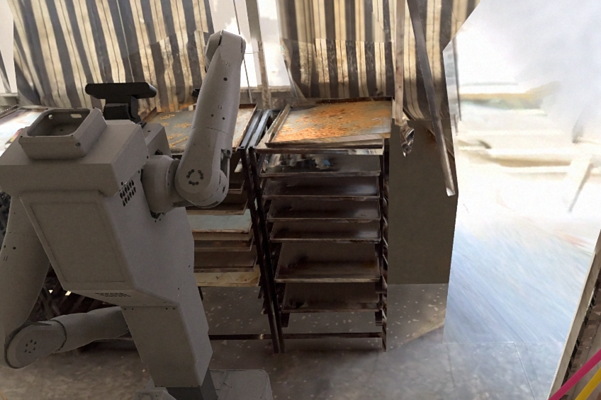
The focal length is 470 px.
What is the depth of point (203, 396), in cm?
168.4
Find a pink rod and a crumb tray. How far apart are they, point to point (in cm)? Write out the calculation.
Pink rod: at (594, 362), depth ≈ 141.6 cm
Crumb tray: at (294, 127), depth ≈ 185.8 cm
Offset in the image plane ≈ 124.2 cm
Depth offset = 185.8 - 141.6 = 44.2 cm
Distance = √(offset in the image plane² + depth offset²) = √(124.2² + 44.2²) = 131.8 cm
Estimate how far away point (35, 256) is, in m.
1.210
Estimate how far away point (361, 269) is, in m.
2.086
